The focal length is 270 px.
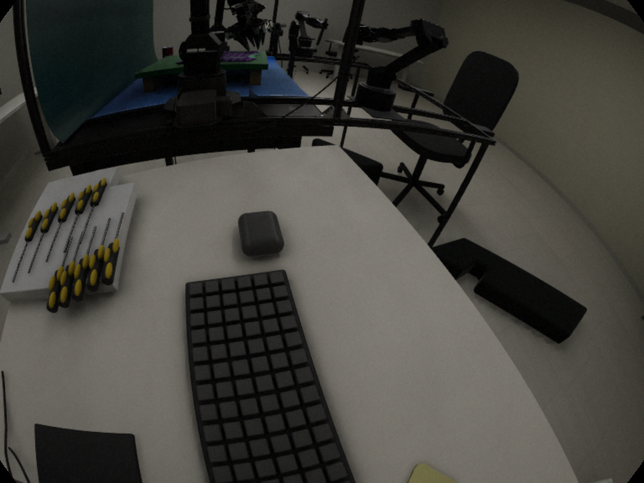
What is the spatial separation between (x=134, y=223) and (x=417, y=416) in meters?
0.446

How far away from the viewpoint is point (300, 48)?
1.283 meters

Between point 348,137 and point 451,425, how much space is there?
241.1 cm

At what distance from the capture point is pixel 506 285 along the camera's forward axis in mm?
1201

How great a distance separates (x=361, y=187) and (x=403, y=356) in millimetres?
311

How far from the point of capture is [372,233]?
39.9 centimetres

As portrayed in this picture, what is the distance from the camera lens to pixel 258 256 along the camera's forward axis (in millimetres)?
330

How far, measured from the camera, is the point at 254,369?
0.219 meters

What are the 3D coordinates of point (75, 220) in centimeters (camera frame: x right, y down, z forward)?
(-36.1, -3.0, 27.4)

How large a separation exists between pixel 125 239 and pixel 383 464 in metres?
0.409

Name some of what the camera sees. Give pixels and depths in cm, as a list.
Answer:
- tool tray [31,284]: 19.9 cm
- board [152,77]: 68.1 cm
- keyboard [234,384]: 21.1 cm
- dark grey rounded block [253,242]: 31.6 cm

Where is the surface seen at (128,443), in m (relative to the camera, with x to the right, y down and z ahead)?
(-0.175, 0.182, 0.148)

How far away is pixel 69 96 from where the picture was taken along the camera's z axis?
16.25 inches

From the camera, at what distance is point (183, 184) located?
0.412m

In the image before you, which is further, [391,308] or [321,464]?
[391,308]

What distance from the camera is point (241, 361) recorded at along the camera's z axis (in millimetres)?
222

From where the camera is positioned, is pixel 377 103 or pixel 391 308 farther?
pixel 377 103

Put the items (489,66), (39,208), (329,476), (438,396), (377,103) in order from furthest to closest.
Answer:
(489,66) → (377,103) → (39,208) → (438,396) → (329,476)
